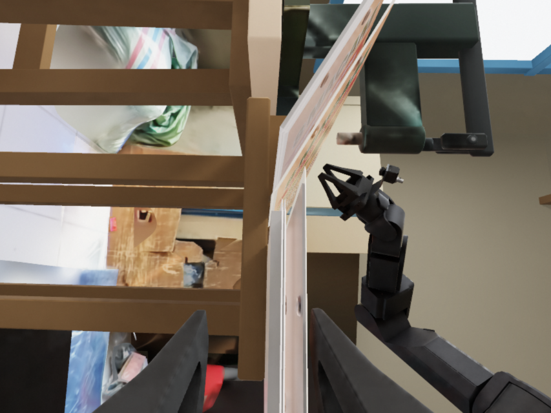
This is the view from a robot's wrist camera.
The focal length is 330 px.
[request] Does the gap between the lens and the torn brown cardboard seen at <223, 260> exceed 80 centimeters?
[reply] yes
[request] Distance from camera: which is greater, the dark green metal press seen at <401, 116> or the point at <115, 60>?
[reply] That's the point at <115, 60>.
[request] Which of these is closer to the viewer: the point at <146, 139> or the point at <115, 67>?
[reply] the point at <115, 67>
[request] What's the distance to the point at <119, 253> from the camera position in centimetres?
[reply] The camera is 134.6 centimeters from the point at <119, 253>.
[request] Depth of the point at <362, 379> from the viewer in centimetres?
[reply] 6.7 centimeters or so.
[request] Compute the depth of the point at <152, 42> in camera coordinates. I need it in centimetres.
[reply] The point at <152, 42> sits about 105.4 centimeters away.
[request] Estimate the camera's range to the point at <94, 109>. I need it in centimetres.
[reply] The camera is 101.2 centimeters from the point at <94, 109>.
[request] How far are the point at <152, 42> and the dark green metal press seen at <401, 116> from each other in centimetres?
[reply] The distance is about 91.8 centimeters.
